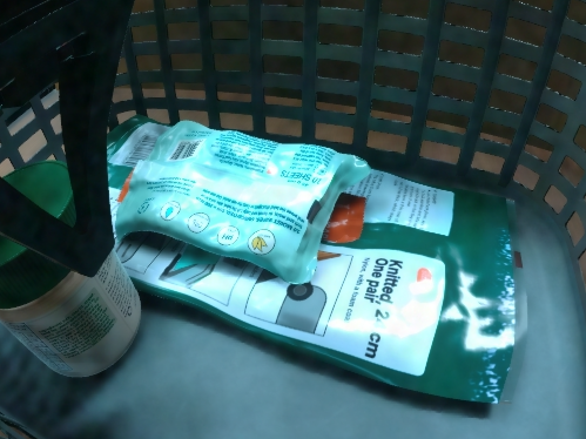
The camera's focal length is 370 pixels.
**Question:** The jar at <83, 332> — depth in metres? Leave out the unit.
**Answer:** 0.135

**Question:** Could you estimate how far pixel <579, 48> is from the camera in metres? Leave out the unit.
**Answer:** 0.262

**Question:** depth from camera for pixel <83, 409>
Use metres. Leave out the unit.
**Answer:** 0.142

**Question:** What's the camera depth reading for pixel <247, 121> in metres? Leave out the unit.
**Answer:** 0.375

**Question:** Depth estimate for pixel <34, 254>, please. Use metres. Leave out the unit.
**Answer:** 0.106

